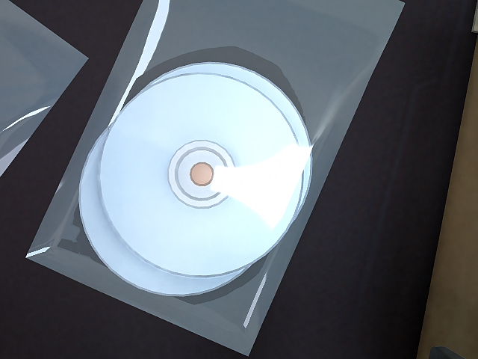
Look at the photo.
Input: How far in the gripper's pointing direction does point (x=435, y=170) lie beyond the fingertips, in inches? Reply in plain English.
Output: Along where the gripper points, the separation between its tips and point (x=435, y=170) is 3.5 inches.
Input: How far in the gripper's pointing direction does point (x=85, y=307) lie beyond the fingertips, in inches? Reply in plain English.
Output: Along where the gripper points, the separation between its tips and point (x=85, y=307) is 2.6 inches.
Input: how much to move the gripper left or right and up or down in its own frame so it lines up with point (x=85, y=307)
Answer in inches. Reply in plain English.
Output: The in-plane displacement from the gripper axis to point (x=85, y=307) amounts to 1.9 inches left and 1.3 inches down.
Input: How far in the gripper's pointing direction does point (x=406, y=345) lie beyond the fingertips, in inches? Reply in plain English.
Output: Along where the gripper points, the separation between its tips and point (x=406, y=345) is 2.4 inches.
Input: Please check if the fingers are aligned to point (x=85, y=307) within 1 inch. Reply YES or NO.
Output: NO
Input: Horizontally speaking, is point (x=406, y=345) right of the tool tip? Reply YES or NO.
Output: YES
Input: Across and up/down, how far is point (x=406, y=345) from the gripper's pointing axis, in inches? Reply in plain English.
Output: To line the gripper up with point (x=406, y=345) in its own frame, it should move 2.9 inches right and 2.0 inches down.
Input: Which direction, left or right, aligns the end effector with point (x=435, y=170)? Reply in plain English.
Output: In this image, point (x=435, y=170) sits on the gripper's right.
